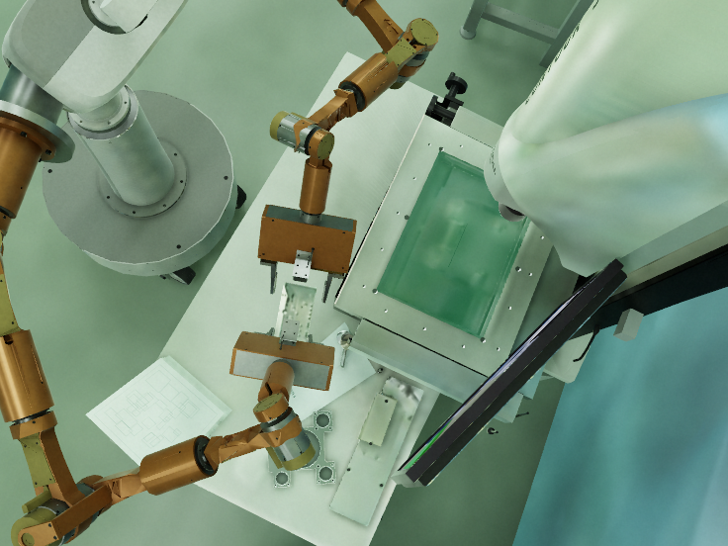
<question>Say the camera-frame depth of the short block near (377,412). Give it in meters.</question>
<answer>1.45 metres</answer>
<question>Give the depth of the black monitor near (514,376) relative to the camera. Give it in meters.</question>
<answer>0.92 metres</answer>
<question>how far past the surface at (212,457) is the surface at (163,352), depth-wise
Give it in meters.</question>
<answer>0.56 metres</answer>
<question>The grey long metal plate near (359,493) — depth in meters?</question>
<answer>1.43 metres</answer>
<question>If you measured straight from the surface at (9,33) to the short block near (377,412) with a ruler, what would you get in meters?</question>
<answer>0.98 metres</answer>
